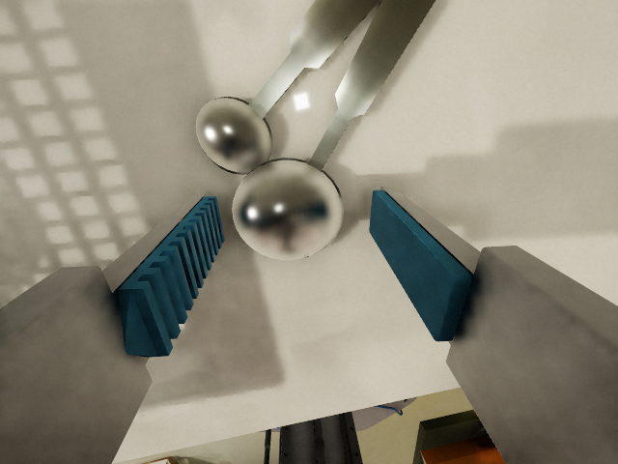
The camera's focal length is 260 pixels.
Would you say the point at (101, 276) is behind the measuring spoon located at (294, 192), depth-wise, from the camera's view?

No

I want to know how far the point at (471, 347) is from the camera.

4.4 centimeters

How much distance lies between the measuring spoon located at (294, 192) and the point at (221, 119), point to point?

3.0 centimeters

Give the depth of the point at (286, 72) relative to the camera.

8.1 centimeters

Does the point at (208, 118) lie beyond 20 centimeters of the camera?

No

